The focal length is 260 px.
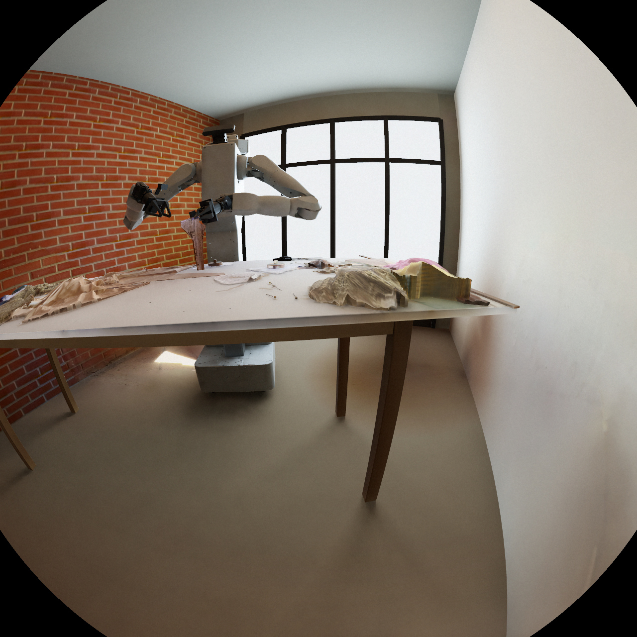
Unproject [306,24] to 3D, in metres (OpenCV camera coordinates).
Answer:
(-0.085, -2.052, 0.999)

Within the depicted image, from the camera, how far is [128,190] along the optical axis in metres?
1.762

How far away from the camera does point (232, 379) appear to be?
4.994 feet

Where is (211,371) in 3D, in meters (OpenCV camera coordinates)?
(-0.646, 0.318, 1.484)

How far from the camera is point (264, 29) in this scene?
1027 millimetres

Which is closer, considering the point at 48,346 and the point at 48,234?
the point at 48,346

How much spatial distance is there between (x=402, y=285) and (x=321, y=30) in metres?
2.068

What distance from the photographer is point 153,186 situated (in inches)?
79.72

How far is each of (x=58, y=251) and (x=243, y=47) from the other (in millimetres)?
2124

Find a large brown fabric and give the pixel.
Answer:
[137,278]

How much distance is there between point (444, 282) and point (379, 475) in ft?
2.294

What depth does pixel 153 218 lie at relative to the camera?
2.126 meters

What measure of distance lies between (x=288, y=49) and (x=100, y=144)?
5.718 feet

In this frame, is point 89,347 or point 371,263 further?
point 371,263

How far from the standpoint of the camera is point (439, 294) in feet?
1.887

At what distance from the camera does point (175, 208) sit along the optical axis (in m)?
2.389

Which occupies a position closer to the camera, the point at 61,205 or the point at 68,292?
the point at 68,292

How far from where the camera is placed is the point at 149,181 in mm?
1965

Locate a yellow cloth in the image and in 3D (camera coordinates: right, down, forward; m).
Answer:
(440, 283), at (0.284, -0.081, 0.567)
